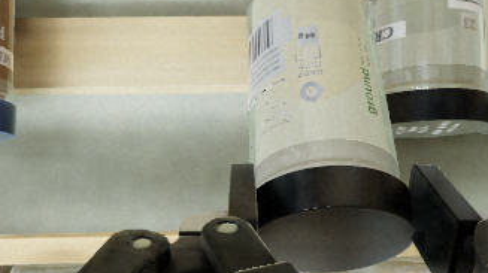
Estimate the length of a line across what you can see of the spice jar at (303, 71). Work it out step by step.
Real size ≈ 4.5 cm
Edges: (247, 74), (380, 68)
Size in pixels = √((380 - 247)² + (74 - 68)²) = 133 px
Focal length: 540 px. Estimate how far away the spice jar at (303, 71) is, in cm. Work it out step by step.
Depth = focal length · real size / size in pixels = 540 · 4.5 / 133 = 18.3 cm
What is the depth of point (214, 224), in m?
0.121
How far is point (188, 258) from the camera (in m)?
0.118
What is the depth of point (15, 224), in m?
0.269
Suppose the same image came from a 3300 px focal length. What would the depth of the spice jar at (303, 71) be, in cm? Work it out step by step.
Depth = focal length · real size / size in pixels = 3300 · 4.5 / 133 = 111.7 cm
